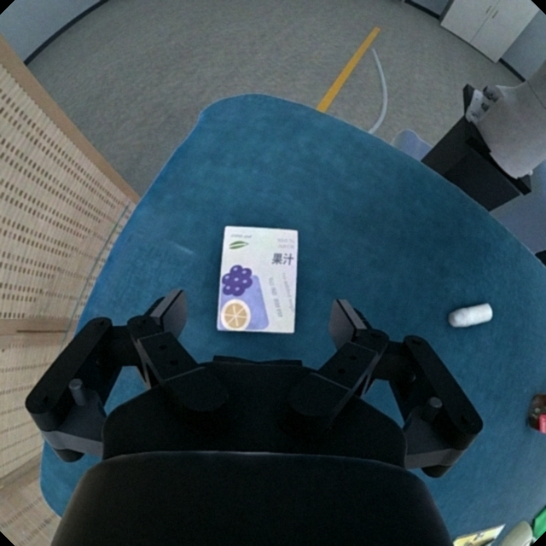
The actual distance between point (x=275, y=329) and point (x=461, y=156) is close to four hundred thirty-nine millimetres.
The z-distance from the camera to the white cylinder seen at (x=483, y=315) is two hundred forty-two millimetres.
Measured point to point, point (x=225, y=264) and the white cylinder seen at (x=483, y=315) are three hundred four millimetres apart.
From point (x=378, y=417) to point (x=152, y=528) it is sixty-three millimetres.
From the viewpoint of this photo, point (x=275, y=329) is two hundred two millimetres away.
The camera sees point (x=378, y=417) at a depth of sixty millimetres.
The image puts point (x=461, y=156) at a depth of three hundred forty-one millimetres.
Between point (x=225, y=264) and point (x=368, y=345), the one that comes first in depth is point (x=368, y=345).
